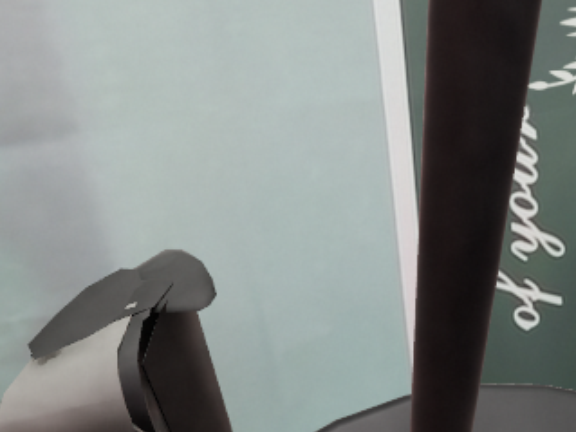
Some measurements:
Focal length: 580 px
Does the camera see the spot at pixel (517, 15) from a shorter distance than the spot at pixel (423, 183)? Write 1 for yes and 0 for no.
1
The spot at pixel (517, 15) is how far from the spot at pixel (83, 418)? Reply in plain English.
The real-world distance between the spot at pixel (83, 418) and the spot at pixel (517, 15) is approximately 3.8 inches.
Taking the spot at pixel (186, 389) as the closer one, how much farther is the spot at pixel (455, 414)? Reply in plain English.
Along the optical axis, the spot at pixel (455, 414) is offset behind the spot at pixel (186, 389) by 2.5 inches.
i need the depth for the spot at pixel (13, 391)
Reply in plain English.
From the viewpoint of this photo, the spot at pixel (13, 391) is 3.4 inches away.
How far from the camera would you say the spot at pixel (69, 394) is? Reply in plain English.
From where the picture was taken, the spot at pixel (69, 394) is about 3.4 inches away.
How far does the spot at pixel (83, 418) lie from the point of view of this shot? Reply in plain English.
The range from the camera to the spot at pixel (83, 418) is 3.4 inches.
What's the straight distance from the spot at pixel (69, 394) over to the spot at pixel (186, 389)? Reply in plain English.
The Euclidean distance from the spot at pixel (69, 394) to the spot at pixel (186, 389) measures 0.9 inches.
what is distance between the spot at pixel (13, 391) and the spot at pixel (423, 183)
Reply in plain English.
Straight-line distance, the spot at pixel (13, 391) to the spot at pixel (423, 183): 3.4 inches.
